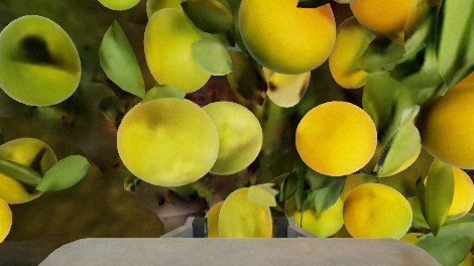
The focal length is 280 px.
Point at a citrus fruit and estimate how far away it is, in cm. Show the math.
Pixel: (30, 54)
Opposite edges: (36, 15), (36, 105)
Size in the image = 105 − 15 = 90 px
Actual size ≈ 6.4 cm
Distance from the camera = focal length × actual size ÷ size in the image = 280 × 6.4 ÷ 90 = 19.9 cm
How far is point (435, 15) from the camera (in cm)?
13.5
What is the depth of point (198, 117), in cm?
17.3
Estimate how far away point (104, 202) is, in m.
0.35
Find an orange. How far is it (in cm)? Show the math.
Pixel: (345, 149)
Opposite edges: (295, 139), (377, 139)
Size in the image = 377 − 295 = 82 px
Actual size ≈ 5.1 cm
Distance from the camera = focal length × actual size ÷ size in the image = 280 × 5.1 ÷ 82 = 17.4 cm
